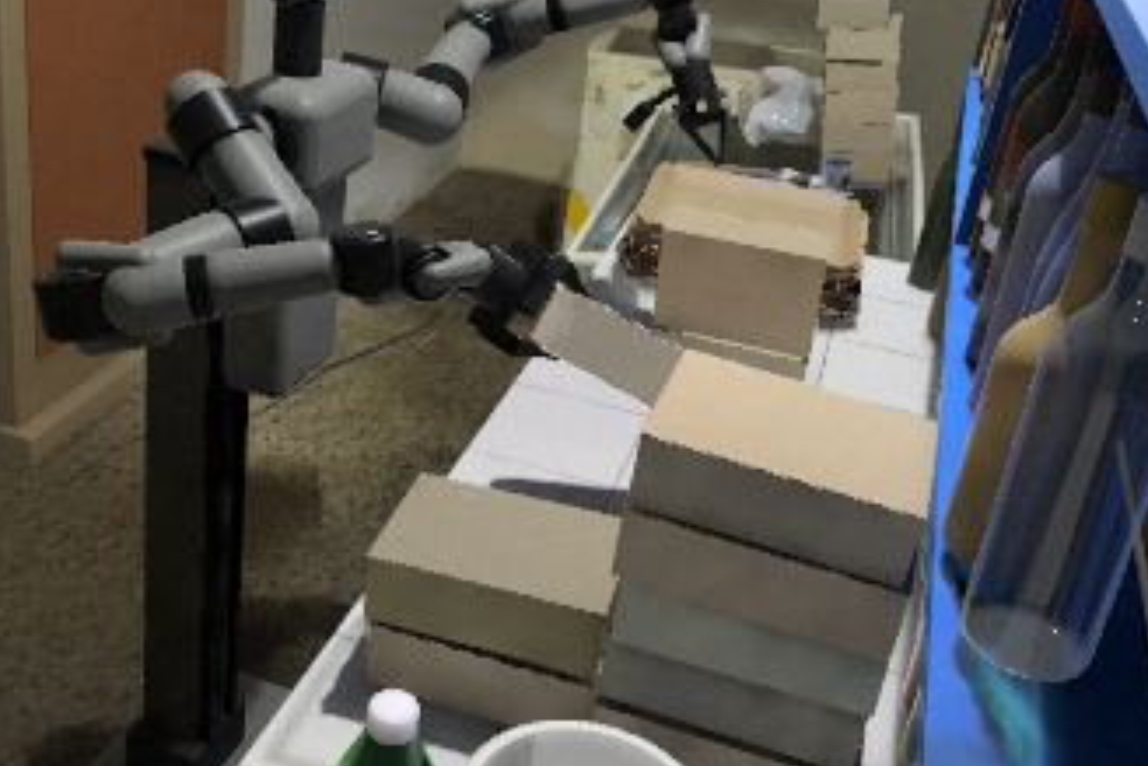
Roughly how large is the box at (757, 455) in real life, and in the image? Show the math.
Real size ≈ 21.8 cm
Endpoints: (647, 422), (927, 507)
Apparent size = √((927 − 647)² + (507 − 422)²) = 293 px
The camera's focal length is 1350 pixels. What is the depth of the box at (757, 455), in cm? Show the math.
Depth = focal length × real size ÷ apparent size = 1350 × 21.8 ÷ 293 = 100.4 cm
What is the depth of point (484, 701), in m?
1.24
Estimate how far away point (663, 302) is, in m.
1.90
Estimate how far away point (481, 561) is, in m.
1.23
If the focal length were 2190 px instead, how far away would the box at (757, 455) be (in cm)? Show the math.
Depth = focal length × real size ÷ apparent size = 2190 × 21.8 ÷ 293 = 162.9 cm
